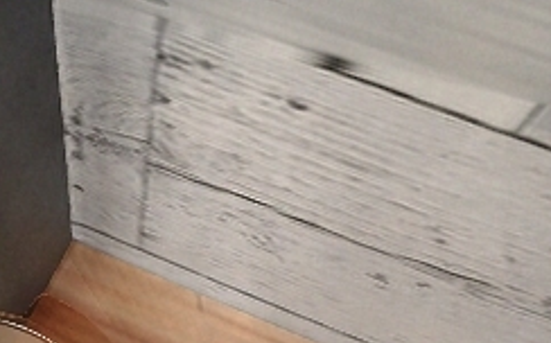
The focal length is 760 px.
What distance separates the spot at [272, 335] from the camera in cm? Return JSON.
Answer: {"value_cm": 23.9}
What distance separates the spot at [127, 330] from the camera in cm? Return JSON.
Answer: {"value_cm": 23.1}
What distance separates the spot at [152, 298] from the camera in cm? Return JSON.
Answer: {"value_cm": 23.8}
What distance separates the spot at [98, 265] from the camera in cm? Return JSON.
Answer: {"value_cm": 24.0}
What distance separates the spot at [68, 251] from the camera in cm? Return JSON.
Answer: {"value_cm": 24.1}
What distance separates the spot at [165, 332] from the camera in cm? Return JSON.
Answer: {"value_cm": 23.3}
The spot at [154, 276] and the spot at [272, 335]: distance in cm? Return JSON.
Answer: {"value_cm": 4.2}
